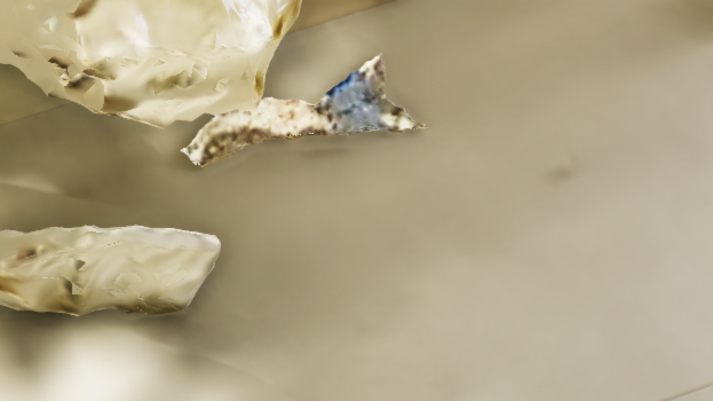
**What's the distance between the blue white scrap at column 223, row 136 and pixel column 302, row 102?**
3.8 cm

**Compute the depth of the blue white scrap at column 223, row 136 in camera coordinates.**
117.7 cm

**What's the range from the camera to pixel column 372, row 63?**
119.2 cm

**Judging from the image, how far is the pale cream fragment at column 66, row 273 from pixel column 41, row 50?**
9.4 cm

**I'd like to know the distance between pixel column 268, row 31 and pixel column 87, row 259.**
12.6 cm

